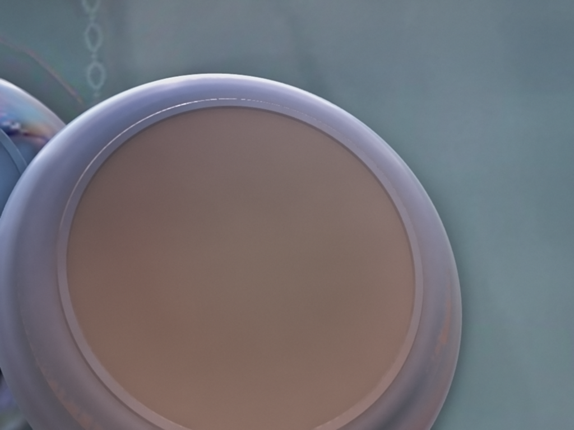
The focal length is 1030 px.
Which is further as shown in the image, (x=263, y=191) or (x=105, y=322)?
(x=263, y=191)

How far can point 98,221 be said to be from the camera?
500mm

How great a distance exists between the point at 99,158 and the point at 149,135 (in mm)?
29

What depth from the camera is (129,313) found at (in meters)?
0.485

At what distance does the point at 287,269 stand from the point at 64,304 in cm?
11.0

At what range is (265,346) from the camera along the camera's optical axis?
49.3 cm

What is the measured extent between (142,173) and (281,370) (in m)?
0.121

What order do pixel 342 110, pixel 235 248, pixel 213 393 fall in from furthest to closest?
pixel 342 110 > pixel 235 248 > pixel 213 393

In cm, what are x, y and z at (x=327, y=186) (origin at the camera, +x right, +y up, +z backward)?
(2.1, 1.5, -53.6)

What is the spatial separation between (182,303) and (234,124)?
10.3cm

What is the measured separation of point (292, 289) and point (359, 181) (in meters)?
0.073

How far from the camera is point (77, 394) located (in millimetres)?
468

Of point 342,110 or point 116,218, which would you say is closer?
point 116,218

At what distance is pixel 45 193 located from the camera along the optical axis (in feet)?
1.653

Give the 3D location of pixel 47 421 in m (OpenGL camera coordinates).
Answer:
(-0.111, -0.096, -0.475)

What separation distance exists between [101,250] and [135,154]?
0.182 feet

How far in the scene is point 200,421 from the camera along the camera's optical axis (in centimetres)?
47.2

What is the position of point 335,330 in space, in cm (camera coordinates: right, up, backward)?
(2.4, -5.7, -50.5)

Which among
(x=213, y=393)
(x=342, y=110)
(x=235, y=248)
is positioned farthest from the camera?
(x=342, y=110)

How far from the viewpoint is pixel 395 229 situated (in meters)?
0.534

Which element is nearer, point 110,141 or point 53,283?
point 53,283

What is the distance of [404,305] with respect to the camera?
51.8 cm

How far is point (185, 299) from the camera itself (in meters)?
0.494
